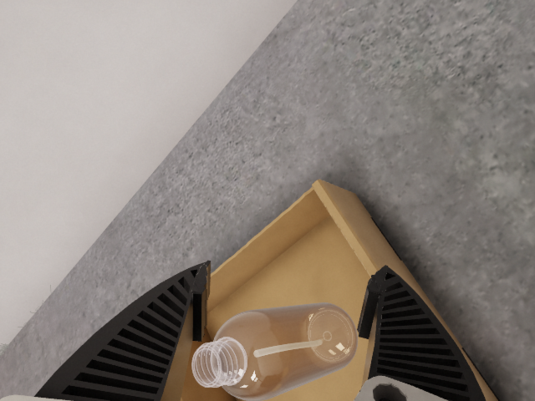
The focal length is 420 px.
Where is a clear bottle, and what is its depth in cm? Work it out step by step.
Pixel: (267, 357)
Opposite edges: (257, 309), (290, 390)
Apparent size = √((290 - 257)² + (390 - 309)²) = 87 px
Real size ≈ 3.7 cm
Distance = focal length · real size / apparent size = 420 · 3.7 / 87 = 17.9 cm
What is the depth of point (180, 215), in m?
0.343
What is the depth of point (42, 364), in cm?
42.6
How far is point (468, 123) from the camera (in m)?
0.226
